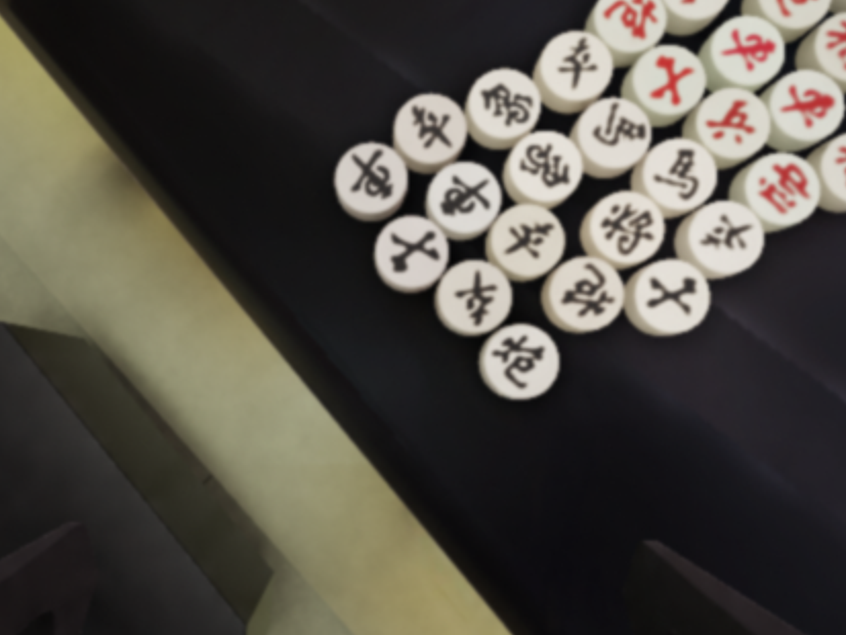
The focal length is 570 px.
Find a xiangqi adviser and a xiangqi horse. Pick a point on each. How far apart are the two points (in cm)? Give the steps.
Xiangqi adviser: at (677, 304), depth ~ 20.1 cm
Xiangqi horse: at (677, 171), depth ~ 20.4 cm
Offset in the image plane ~ 4.8 cm
Depth offset = 20.4 - 20.1 = 0.3 cm
Straight-line distance = sqrt(offset in the image plane**2 + depth offset**2) = sqrt(4.8**2 + 0.3**2) = 4.8 cm
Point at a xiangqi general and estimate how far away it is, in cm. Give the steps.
Location: (619, 216)
Opposite edges: (596, 203), (649, 256)
Size in pixels = sqrt((649 - 596)**2 + (256 - 203)**2) = 75 px
Physical size ~ 2.6 cm
Distance = focal length * physical size / size in pixels = 570 * 2.6 / 75 = 19.8 cm
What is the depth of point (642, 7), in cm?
20.8
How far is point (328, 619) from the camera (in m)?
0.929
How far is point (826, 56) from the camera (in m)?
0.205
